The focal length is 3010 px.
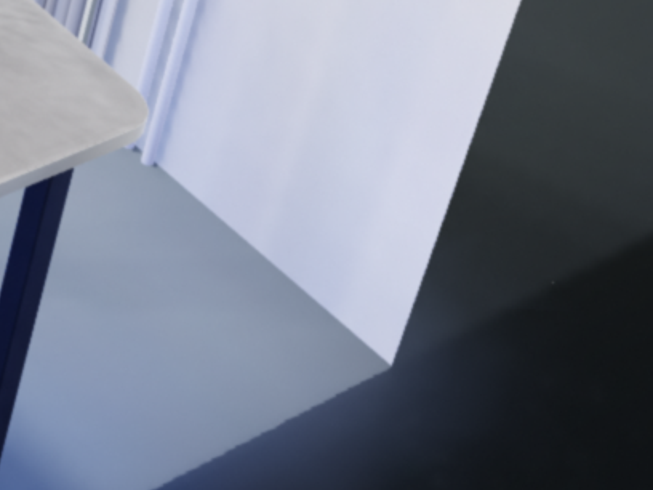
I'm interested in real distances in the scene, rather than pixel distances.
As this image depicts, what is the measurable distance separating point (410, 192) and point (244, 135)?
34.5cm

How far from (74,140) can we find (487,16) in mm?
839

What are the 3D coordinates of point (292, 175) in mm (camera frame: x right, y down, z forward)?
(-53, -107, 4623)

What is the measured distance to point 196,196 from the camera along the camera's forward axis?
479.9cm

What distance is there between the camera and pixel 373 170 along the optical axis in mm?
4493

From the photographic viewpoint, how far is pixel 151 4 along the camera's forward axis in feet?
15.50

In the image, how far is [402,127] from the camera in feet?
14.50

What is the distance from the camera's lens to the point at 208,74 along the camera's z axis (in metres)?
4.68

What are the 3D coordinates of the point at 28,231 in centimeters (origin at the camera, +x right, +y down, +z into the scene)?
(-37.6, -1.7, 379.0)

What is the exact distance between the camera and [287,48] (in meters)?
4.54

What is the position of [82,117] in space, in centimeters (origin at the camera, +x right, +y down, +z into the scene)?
(-29.6, -15.4, 364.5)

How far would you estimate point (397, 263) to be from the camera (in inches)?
178.05

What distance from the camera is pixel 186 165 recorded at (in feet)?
15.72

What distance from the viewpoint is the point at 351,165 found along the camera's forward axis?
452.4cm
